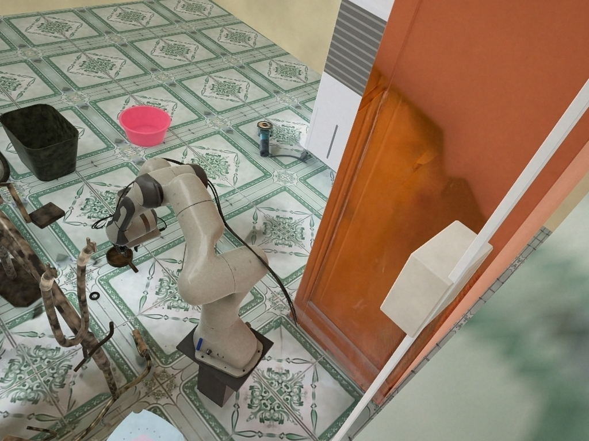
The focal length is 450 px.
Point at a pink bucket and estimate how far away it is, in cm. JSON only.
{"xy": [153, 130], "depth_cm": 262.8}
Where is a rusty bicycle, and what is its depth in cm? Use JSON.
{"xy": [20, 279], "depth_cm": 173.1}
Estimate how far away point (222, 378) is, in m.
1.34
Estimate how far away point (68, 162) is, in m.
2.19
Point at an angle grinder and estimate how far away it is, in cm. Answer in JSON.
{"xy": [263, 128], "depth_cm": 276.4}
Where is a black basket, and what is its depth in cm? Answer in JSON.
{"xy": [33, 140], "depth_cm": 229.0}
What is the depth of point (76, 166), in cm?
228.4
